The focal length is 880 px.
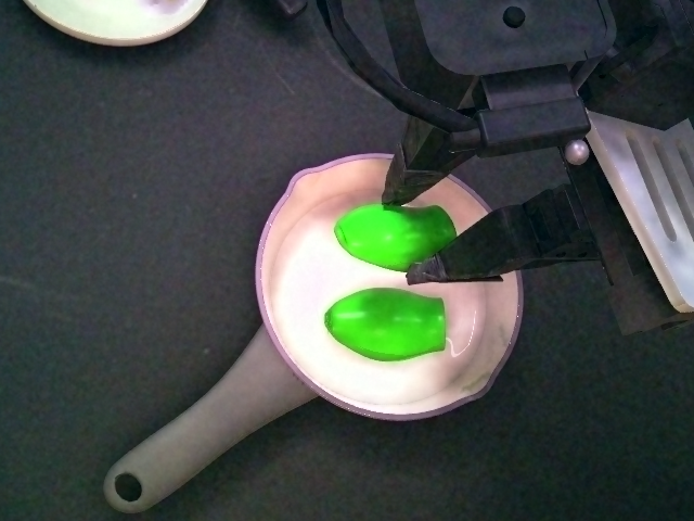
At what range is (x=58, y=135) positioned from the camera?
39.8 centimetres

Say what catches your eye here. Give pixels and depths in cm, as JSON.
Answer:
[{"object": "toy pan", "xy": [292, 256], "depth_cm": 39.9}]

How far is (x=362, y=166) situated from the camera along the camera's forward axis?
1.304ft

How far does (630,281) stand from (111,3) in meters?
0.289

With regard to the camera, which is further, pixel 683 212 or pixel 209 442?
pixel 209 442

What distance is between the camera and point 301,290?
1.309ft

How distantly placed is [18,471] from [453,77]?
0.243 meters

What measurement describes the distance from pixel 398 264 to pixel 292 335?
2.43 inches

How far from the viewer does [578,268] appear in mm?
452

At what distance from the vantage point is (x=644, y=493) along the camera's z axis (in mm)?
415

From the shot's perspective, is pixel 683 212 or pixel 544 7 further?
pixel 683 212

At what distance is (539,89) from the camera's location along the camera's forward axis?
0.674 ft

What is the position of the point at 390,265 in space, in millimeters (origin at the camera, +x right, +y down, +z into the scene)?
(18, 2, 359)

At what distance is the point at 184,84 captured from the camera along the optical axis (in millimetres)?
427

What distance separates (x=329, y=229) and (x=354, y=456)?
0.104 m

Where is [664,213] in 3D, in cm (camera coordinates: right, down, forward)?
(9.6, -1.4, 26.5)

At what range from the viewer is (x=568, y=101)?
206mm

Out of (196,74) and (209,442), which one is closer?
(209,442)
